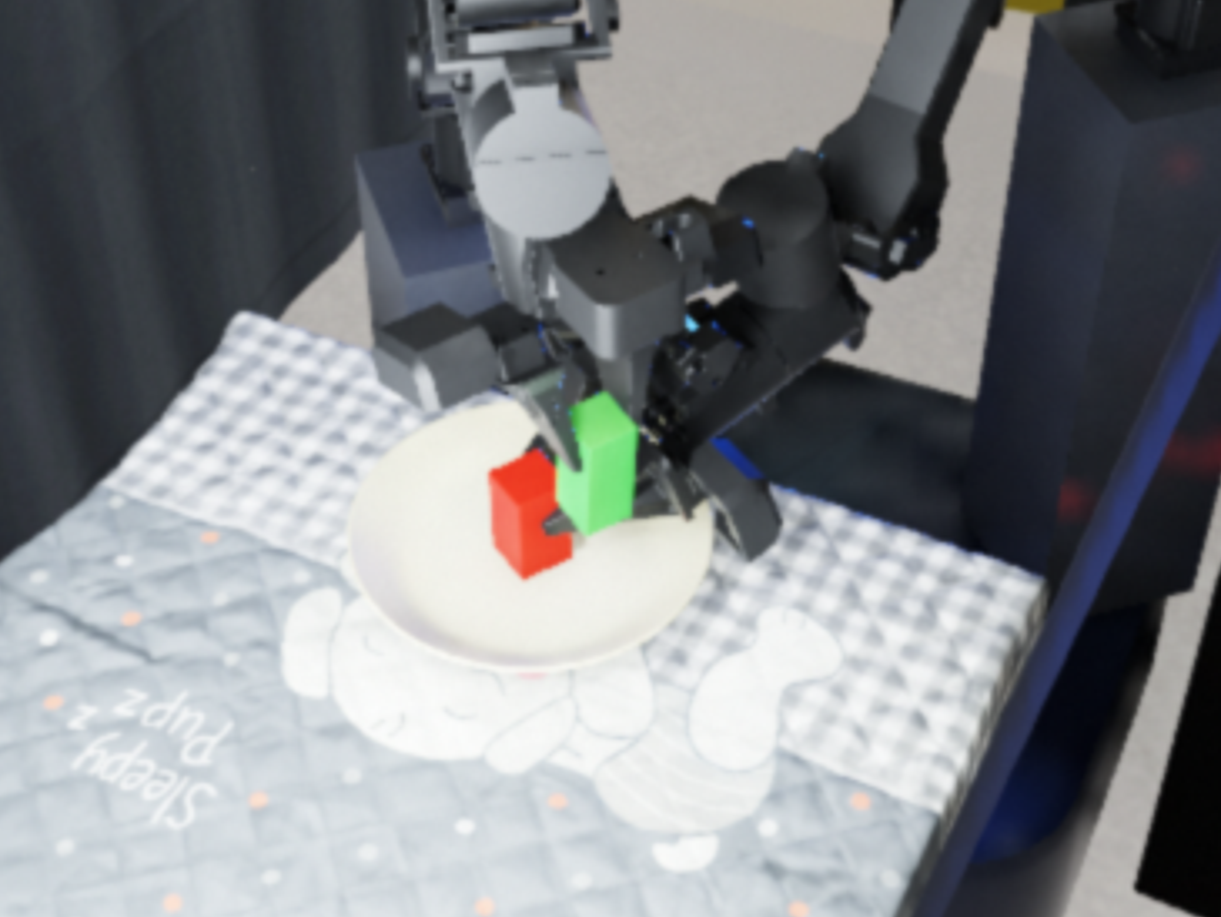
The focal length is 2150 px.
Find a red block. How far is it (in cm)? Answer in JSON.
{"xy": [516, 483], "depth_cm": 113.9}
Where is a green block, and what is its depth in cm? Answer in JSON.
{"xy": [590, 486], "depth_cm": 104.5}
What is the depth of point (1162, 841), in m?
1.778
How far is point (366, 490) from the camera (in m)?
1.197
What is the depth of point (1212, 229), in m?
1.511
